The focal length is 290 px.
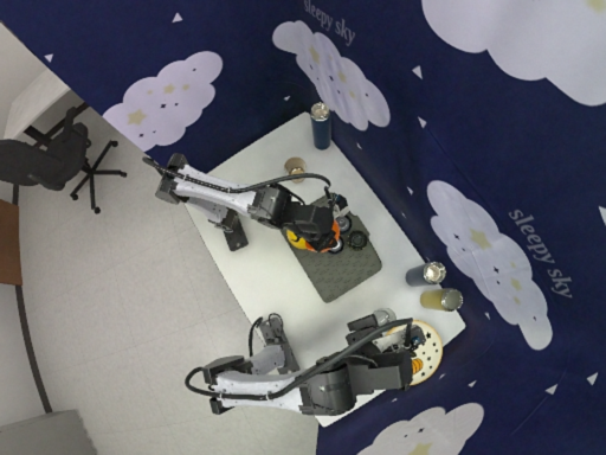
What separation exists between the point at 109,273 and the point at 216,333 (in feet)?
3.166

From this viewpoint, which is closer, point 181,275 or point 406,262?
point 406,262

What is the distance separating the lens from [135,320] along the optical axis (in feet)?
5.583

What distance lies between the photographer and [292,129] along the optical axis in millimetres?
1077

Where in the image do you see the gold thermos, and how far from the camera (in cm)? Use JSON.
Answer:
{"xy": [449, 296], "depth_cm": 77.1}

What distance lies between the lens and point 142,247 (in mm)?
1818

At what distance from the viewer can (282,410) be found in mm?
1499

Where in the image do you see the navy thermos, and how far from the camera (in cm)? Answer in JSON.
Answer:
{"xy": [323, 143], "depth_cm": 99.8}

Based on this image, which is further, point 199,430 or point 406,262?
point 199,430

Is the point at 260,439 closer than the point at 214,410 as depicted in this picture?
No

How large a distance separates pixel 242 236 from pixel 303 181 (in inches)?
11.38

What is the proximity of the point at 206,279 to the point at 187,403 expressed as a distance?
85.6cm

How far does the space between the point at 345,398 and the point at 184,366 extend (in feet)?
5.360

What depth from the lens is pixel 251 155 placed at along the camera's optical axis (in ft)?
3.499

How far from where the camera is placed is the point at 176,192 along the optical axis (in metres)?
0.578

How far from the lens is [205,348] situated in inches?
63.96

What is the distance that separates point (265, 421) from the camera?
1.489 meters

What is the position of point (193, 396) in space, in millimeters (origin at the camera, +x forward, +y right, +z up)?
(1555, -704, -1085)

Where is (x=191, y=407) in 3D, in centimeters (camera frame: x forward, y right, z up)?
(153.8, -72.7, -116.6)
